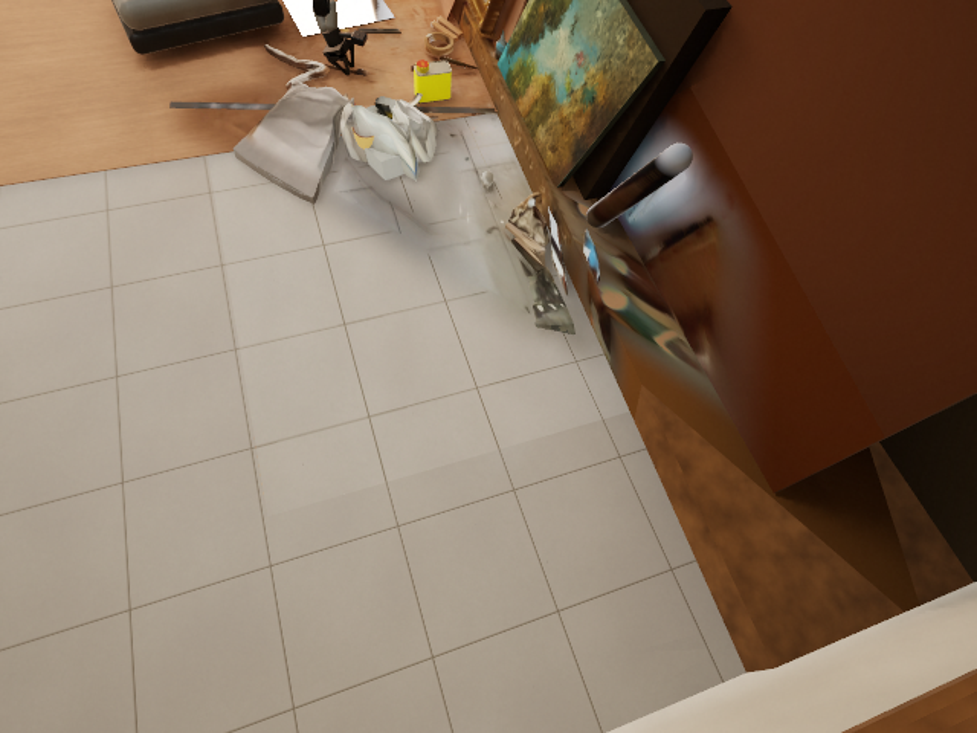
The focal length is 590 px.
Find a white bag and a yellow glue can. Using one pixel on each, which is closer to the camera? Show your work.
White bag: at (411, 147), depth ≈ 170.3 cm
Yellow glue can: at (423, 84), depth ≈ 187.8 cm
Compare the depths: 170.3 < 187.8
Answer: white bag
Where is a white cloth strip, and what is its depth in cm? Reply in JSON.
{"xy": [316, 66], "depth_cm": 195.3}
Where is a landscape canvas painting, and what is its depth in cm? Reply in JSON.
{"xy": [593, 67], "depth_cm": 155.0}
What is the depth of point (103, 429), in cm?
132.7
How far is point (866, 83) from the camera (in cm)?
105.1
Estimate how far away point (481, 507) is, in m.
1.31
